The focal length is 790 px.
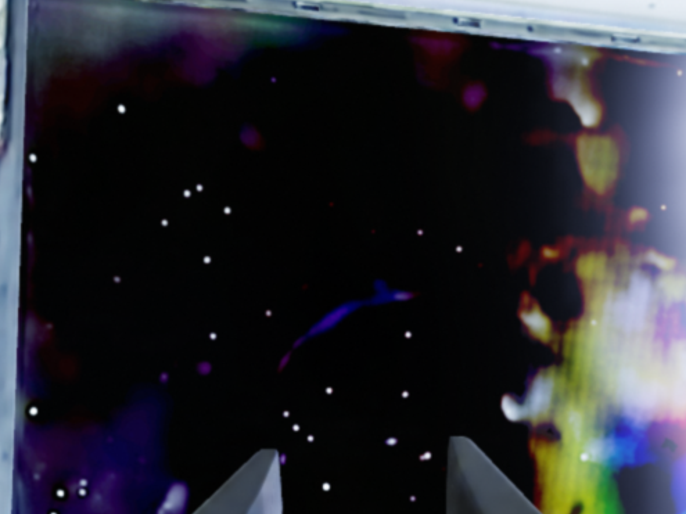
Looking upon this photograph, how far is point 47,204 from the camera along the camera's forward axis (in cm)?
20.1

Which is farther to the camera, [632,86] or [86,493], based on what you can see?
[86,493]

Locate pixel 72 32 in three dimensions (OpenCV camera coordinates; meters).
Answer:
(-0.065, -0.054, 0.194)

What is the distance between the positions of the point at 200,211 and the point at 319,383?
0.053m

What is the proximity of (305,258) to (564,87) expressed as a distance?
0.250 feet

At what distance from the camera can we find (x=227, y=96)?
195mm

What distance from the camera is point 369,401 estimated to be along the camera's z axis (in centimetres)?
20.3

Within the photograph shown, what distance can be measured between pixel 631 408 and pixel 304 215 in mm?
97

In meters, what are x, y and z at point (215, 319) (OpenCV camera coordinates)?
(-0.032, 0.016, 0.202)

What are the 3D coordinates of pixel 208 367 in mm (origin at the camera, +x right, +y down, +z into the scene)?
(-34, 28, 204)

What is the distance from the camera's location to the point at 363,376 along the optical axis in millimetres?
203

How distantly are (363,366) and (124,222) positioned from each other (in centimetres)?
7.0

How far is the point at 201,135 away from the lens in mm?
196

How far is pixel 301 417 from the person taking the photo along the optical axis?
205 mm

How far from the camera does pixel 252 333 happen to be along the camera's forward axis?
20.2 cm

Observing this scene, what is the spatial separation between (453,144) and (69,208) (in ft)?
0.317

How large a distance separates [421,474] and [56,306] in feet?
0.339

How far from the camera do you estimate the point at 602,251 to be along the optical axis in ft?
0.641

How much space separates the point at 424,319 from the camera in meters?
0.200
